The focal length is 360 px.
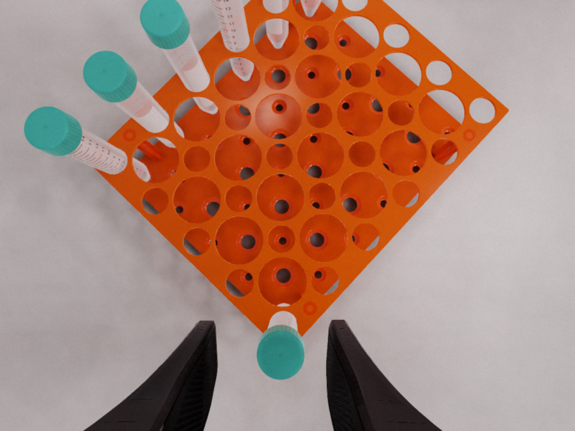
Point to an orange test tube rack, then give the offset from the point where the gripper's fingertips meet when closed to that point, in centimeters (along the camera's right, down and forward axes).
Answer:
(340, 150), offset (4.6, -9.4, 14.0)

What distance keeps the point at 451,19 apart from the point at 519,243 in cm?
18.7

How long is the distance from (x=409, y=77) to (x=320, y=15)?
8.6cm

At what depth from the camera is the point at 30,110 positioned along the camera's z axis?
0.283m

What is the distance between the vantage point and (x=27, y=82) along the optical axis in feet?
0.937

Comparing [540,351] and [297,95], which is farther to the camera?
[540,351]

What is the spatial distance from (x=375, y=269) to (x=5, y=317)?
283 millimetres

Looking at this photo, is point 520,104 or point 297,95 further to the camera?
point 520,104

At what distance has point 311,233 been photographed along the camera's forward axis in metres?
0.266

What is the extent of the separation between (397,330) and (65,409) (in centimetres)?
25.3

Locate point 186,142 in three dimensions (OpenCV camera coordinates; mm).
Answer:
(-63, -45, 222)

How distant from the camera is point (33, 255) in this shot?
27.3 centimetres

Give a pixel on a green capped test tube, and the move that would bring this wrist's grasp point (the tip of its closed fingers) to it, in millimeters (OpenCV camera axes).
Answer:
(91, 149), offset (-95, -79, 53)

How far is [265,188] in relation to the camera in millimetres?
267

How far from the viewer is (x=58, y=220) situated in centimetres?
27.5

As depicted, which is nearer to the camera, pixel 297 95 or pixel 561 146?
pixel 297 95

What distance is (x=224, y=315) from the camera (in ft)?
0.879

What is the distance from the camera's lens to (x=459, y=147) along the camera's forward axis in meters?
0.221

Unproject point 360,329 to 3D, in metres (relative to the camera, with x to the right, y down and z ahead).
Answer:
(0.055, 0.085, 0.267)
